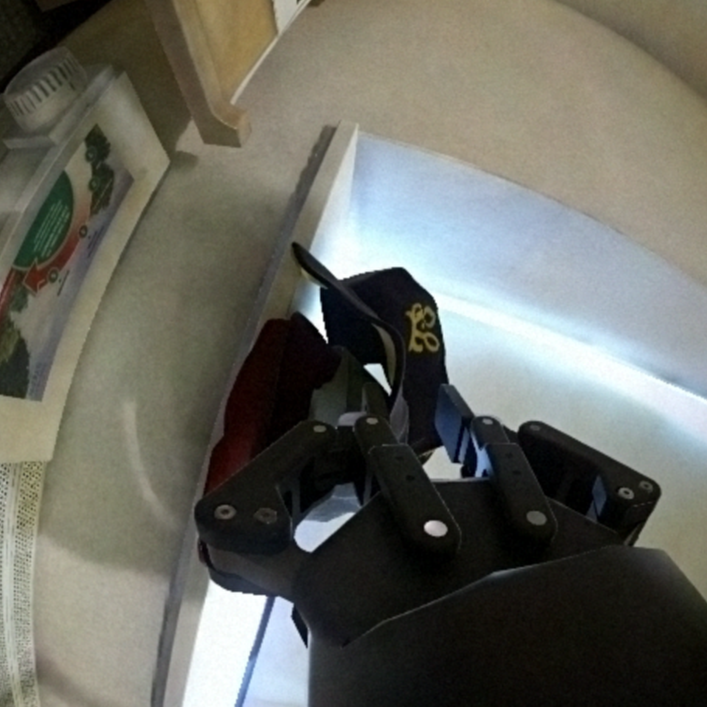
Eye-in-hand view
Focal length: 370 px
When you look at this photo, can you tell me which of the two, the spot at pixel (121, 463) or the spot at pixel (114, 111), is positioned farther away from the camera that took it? the spot at pixel (121, 463)
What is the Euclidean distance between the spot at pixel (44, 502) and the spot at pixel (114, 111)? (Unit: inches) approx. 13.4 in
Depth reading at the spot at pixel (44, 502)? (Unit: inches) approx. 9.0 in
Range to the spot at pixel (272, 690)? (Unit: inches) approx. 18.8 in
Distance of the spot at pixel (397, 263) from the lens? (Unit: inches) approx. 22.7 in
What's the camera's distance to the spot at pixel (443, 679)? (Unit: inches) approx. 1.1 in
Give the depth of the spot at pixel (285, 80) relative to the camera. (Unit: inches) approx. 13.4 in
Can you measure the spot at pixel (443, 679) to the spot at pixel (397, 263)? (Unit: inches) approx. 22.9 in
